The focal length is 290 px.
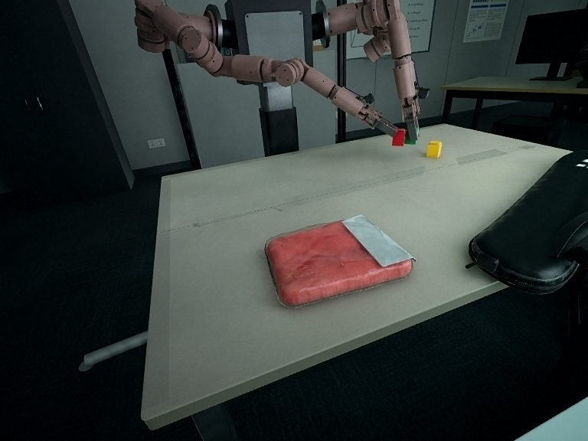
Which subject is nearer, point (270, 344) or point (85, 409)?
point (270, 344)

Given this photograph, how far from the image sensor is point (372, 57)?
1.00 metres

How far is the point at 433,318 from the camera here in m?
1.33

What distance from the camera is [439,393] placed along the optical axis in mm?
1049

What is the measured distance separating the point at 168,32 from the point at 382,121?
26.84 inches

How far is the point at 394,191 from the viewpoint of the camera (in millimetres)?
704

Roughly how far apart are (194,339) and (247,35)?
41.89 inches

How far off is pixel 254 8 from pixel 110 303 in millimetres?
1578

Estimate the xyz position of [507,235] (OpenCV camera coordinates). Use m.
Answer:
(0.337, 0.024, 0.459)

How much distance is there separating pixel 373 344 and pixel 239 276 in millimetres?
978

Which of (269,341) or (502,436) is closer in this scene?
(269,341)

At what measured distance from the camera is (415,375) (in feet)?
3.65

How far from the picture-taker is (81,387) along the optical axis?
1.18 metres

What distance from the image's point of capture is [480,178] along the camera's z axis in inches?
28.73

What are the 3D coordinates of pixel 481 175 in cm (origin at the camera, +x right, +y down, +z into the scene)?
(48.0, -11.4, 74.5)

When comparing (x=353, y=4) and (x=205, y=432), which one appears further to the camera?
(x=353, y=4)

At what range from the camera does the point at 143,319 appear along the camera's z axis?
1.47 m
